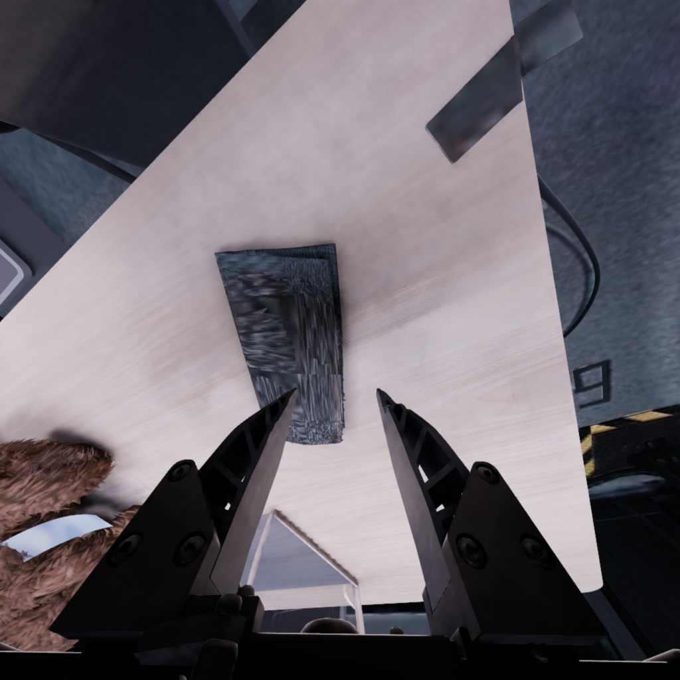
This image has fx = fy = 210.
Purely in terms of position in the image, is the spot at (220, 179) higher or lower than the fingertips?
higher
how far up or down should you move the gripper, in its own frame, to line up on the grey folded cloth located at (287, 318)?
37 millimetres up
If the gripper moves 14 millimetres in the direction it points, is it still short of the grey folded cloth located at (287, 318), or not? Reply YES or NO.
YES
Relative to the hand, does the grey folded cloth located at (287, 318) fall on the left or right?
left
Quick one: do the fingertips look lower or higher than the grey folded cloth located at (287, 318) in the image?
lower
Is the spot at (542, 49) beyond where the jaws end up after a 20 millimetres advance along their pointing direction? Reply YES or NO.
YES
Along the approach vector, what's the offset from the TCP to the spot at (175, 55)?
~69 millimetres
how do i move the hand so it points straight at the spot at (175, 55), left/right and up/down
88 millimetres to the left, 174 millimetres up
